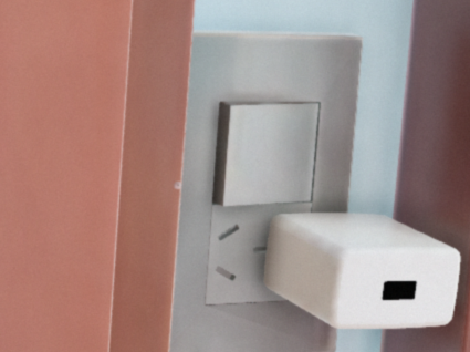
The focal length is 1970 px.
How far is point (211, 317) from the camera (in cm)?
69.6
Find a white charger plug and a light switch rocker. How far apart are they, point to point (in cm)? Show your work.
White charger plug: pixel (319, 252), depth ≈ 66.8 cm
Light switch rocker: pixel (244, 174), depth ≈ 68.7 cm
Difference across the image ≈ 3.7 cm
Depth difference = 68.7 − 66.8 = 1.9 cm
Straight-line distance = √(difference across the image² + depth difference²) = √(3.7² + 1.9²) = 4.2 cm
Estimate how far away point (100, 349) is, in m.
0.610
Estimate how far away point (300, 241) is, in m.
0.680
